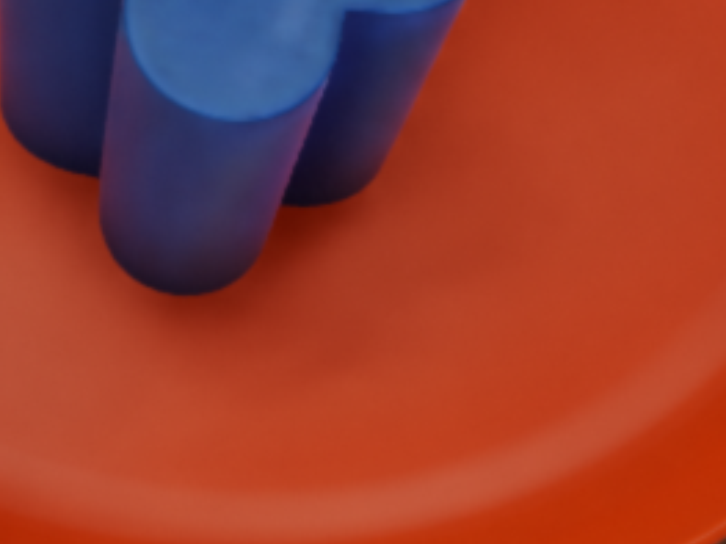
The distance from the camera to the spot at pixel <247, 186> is 136 mm.
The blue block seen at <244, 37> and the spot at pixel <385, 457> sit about 50 mm from each other.
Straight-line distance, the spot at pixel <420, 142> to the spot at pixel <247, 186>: 40 mm.
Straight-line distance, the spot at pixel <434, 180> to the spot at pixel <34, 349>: 49 mm.
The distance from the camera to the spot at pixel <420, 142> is 171 mm.
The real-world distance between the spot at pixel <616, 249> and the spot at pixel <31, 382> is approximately 67 mm.
